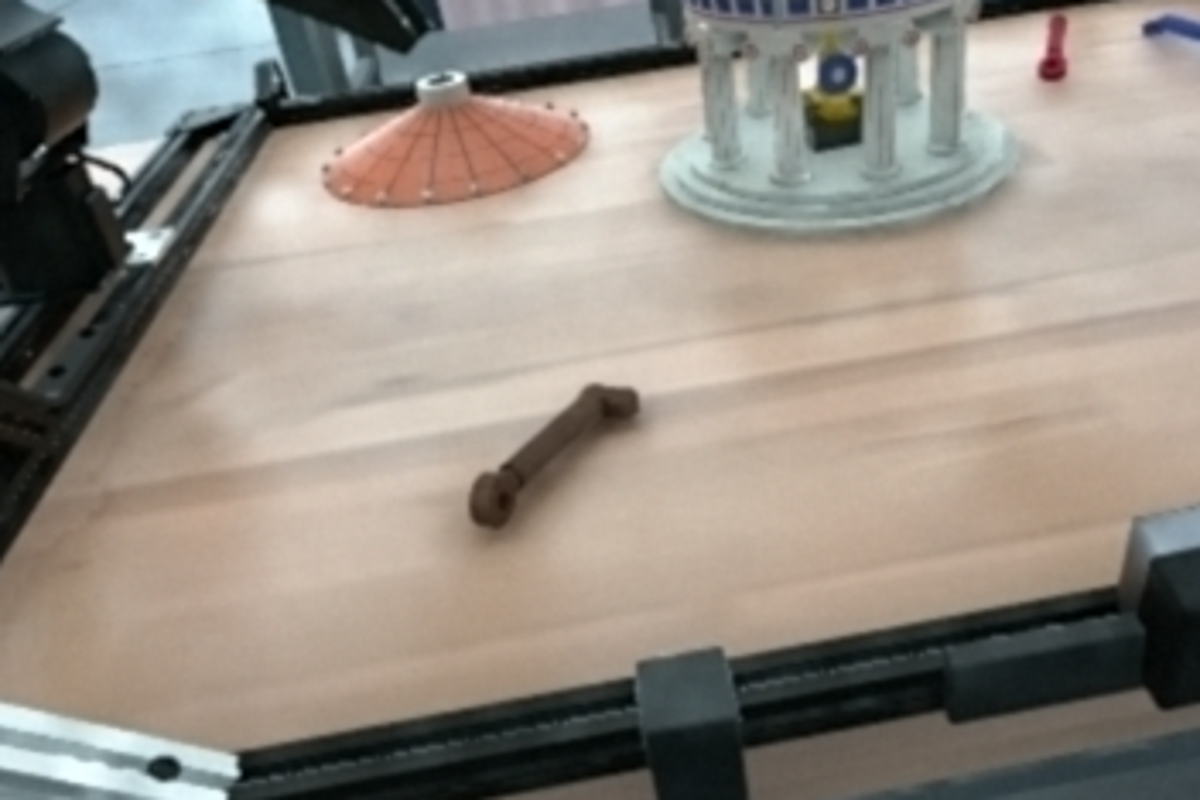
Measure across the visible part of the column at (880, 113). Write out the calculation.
Physical size ≈ 7.7 cm
Edges: (880, 44), (880, 180)
Apparent size = 180 − 44 = 136 px
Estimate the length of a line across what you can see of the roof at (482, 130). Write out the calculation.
Physical size ≈ 19.6 cm
Edges: (331, 161), (577, 112)
Apparent size = √((577 − 331)² + (161 − 112)²) = 251 px
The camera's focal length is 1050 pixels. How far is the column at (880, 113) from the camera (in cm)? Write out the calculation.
Distance from the camera = focal length × physical size / apparent size = 1050 × 7.7 / 136 = 59.4 cm
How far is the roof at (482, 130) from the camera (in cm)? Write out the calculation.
Distance from the camera = focal length × physical size / apparent size = 1050 × 19.6 / 251 = 82.0 cm
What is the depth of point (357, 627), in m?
0.38
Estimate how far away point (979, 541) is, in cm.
38.1
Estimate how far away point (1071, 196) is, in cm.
62.3
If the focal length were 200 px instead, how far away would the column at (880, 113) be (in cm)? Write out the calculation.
Distance from the camera = focal length × physical size / apparent size = 200 × 7.7 / 136 = 11.3 cm
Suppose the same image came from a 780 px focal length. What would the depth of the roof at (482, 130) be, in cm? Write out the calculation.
Distance from the camera = focal length × physical size / apparent size = 780 × 19.6 / 251 = 60.9 cm
